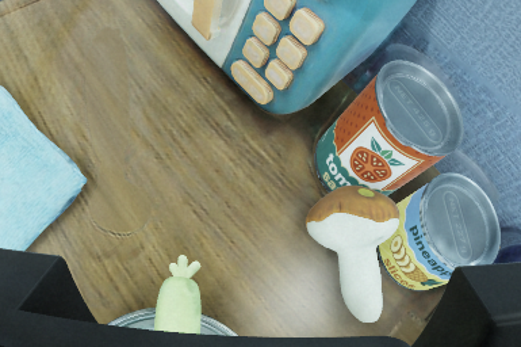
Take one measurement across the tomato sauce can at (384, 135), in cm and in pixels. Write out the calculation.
Actual size ≈ 6.2 cm
Edge pixels: (349, 105), (424, 170)
Size in pixels = √((424 − 349)² + (170 − 105)²) = 99 px
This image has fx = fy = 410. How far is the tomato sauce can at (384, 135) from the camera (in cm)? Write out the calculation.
Depth = focal length × actual size ÷ size in pixels = 410 × 6.2 ÷ 99 = 25.7 cm
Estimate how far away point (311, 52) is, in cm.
22.9
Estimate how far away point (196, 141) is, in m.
0.267
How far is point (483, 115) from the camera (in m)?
0.279
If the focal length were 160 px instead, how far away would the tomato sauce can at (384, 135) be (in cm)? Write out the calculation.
Depth = focal length × actual size ÷ size in pixels = 160 × 6.2 ÷ 99 = 10.0 cm
